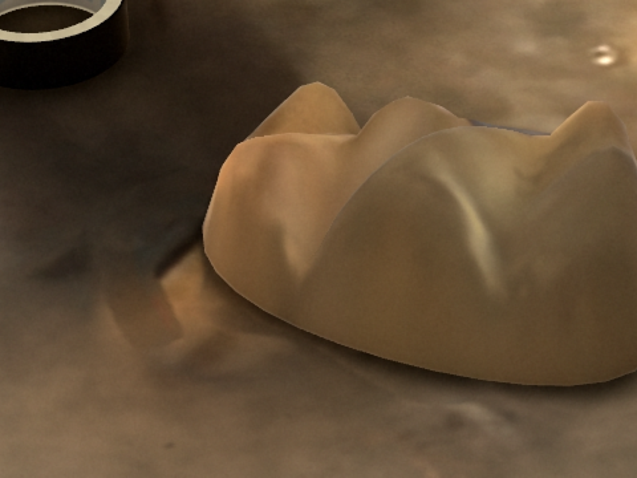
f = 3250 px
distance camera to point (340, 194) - 77.1 centimeters.
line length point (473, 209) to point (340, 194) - 4.0 centimeters.
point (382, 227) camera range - 74.1 centimeters.
